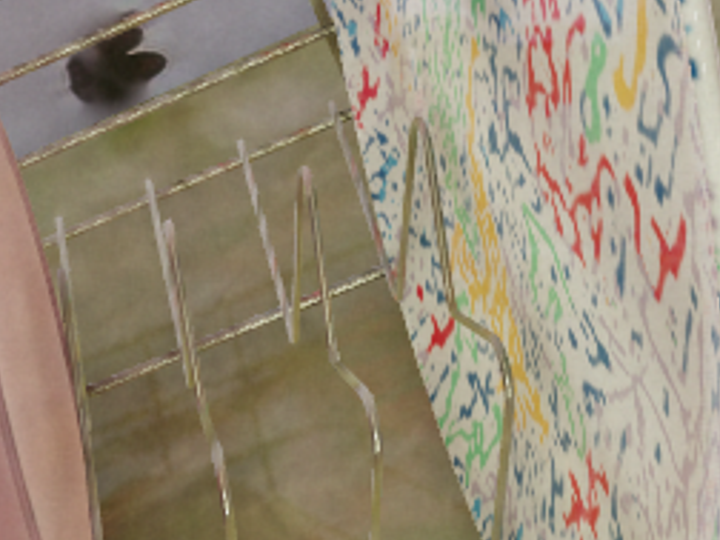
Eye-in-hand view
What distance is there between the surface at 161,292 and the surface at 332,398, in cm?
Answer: 7.4
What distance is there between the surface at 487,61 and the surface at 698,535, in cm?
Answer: 10.3
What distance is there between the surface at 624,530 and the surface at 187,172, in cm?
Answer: 25.9
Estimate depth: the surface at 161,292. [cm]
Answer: 45.5
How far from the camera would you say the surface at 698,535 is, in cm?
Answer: 21.0
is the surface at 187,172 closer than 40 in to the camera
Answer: yes
